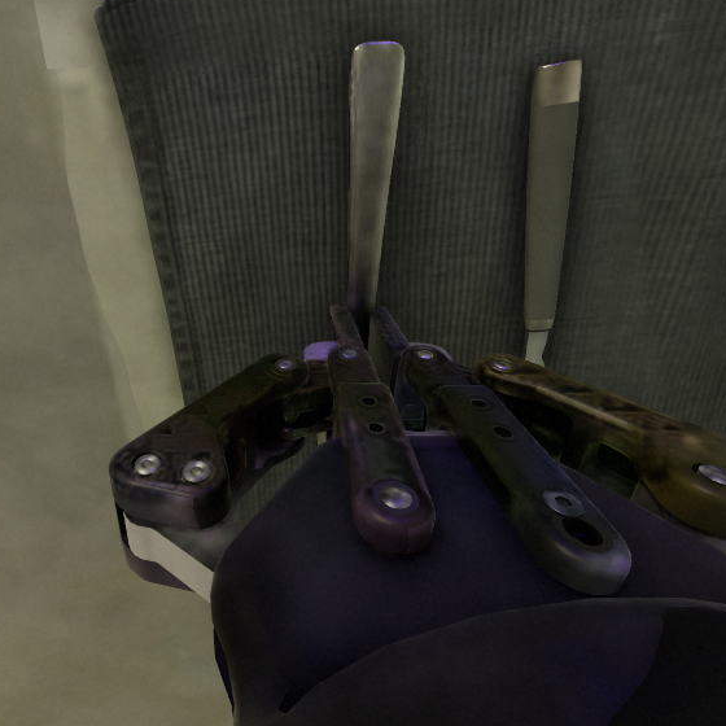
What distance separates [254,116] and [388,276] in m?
0.08

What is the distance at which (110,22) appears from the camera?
0.359ft

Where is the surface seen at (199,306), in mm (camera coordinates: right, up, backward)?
(-72, 26, -168)

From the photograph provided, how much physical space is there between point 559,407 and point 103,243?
161 mm

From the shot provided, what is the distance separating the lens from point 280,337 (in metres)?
0.18

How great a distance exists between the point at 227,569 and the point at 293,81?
0.15m

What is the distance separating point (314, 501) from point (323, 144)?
125 mm

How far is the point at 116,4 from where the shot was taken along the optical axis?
108 mm

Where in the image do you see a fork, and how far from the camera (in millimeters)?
(368,202), 142 millimeters

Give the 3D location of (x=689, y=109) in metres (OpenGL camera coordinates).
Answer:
(0.104, 0.091, -0.174)

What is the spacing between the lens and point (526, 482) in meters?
0.09

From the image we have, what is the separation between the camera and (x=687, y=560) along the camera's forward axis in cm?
8.5

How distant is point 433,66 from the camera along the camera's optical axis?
14.8cm

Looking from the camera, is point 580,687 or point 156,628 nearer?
point 580,687

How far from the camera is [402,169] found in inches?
6.37

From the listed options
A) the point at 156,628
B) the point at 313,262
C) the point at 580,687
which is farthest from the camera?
the point at 156,628

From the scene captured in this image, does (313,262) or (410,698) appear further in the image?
(313,262)

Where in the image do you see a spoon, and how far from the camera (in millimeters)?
[549, 226], 175 millimeters

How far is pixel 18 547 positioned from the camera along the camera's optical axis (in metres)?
0.21
